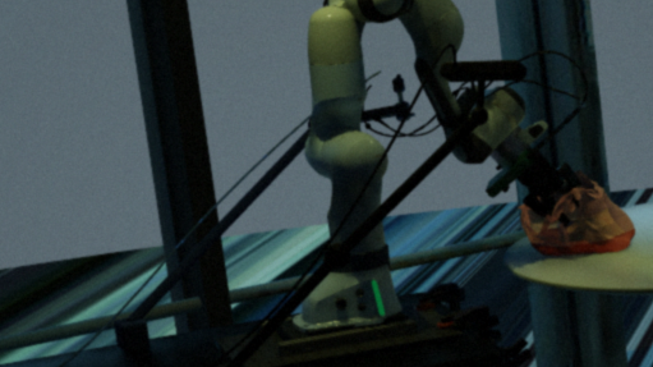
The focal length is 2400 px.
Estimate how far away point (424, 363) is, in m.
4.69
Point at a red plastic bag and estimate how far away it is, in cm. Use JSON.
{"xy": [598, 212], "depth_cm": 507.3}
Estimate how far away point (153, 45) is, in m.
5.70
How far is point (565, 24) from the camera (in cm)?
591.8
